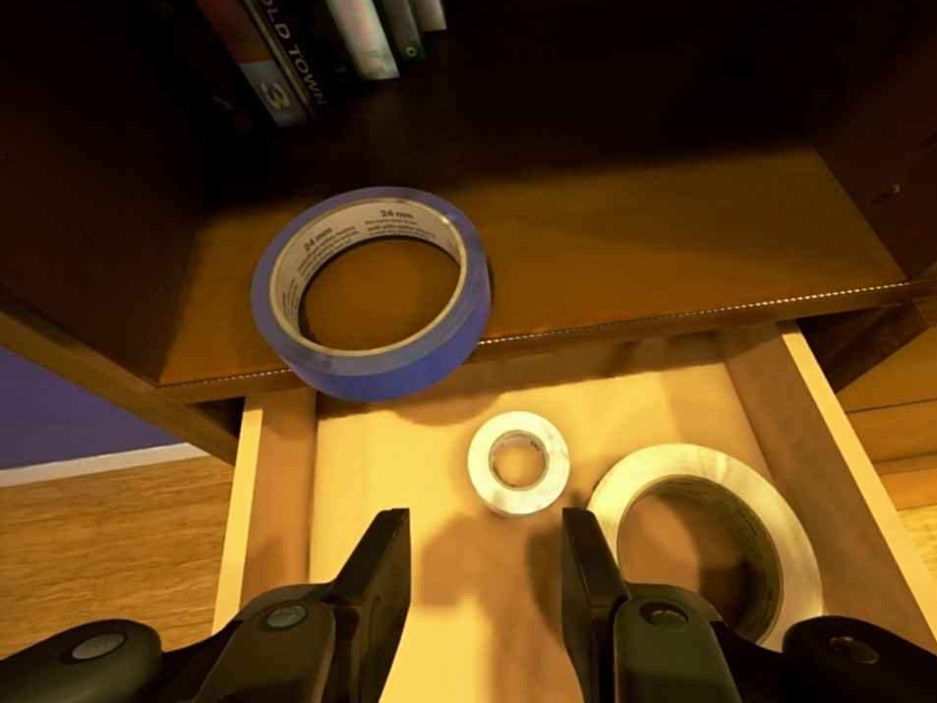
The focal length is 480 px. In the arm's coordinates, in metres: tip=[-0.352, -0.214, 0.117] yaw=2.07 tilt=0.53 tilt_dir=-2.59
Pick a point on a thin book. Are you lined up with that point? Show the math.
Thin book: pixel (251, 0)
Going straight down, the gripper lands at: (507, 591)
Error right in the picture ~ -0.115 m
Error up in the picture ~ 0.240 m
Picture right, in the arm's axes = (cos(yaw), sin(yaw)) = (cos(2.07), sin(2.07)) = (-0.479, 0.878)
Picture up, in the arm's axes = (-sin(yaw), cos(yaw)) = (-0.878, -0.479)
Move = error right * picture right + error up * picture up = -0.115 * (-0.479, 0.878) + 0.240 * (-0.878, -0.479) = (-0.156, -0.216) m
Goal = tip + move = (-0.352, -0.214) + (-0.156, -0.216) = (-0.508, -0.430) m
Distance to move = sqrt((-0.156)**2 + (-0.216)**2) = 0.266 m
Lined up (within 0.02 m)? 0.266 >= 0.02, so no
